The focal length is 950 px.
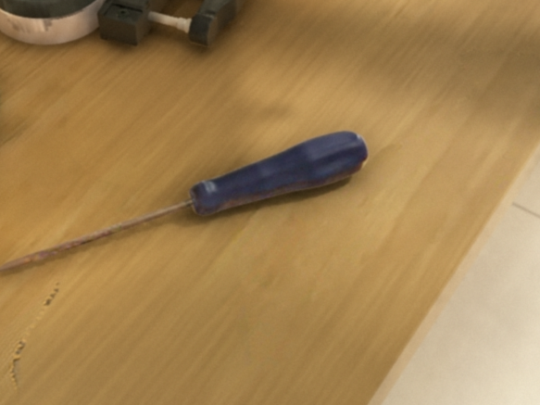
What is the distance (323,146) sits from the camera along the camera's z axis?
1.169 feet

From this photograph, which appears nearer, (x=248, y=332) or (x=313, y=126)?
(x=248, y=332)

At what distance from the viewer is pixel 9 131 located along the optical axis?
1.253 feet

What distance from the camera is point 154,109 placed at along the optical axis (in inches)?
15.43

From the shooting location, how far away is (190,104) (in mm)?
395

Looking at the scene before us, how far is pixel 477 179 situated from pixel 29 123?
182 millimetres

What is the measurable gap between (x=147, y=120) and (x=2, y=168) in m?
0.061

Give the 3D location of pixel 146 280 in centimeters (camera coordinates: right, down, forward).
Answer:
(-4.4, 2.8, 33.9)

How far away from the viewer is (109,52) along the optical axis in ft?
1.356

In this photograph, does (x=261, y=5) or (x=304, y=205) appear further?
(x=261, y=5)

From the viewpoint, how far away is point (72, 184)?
36.5cm

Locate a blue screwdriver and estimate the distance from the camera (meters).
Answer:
(282, 176), 0.353 meters

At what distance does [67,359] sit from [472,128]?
187 mm

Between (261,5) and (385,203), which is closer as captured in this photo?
(385,203)

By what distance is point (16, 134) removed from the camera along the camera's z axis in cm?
38.1

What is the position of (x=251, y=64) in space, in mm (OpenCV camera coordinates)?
(-8, -60, 411)

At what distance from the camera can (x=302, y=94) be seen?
15.75 inches

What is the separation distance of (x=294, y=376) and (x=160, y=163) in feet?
0.347
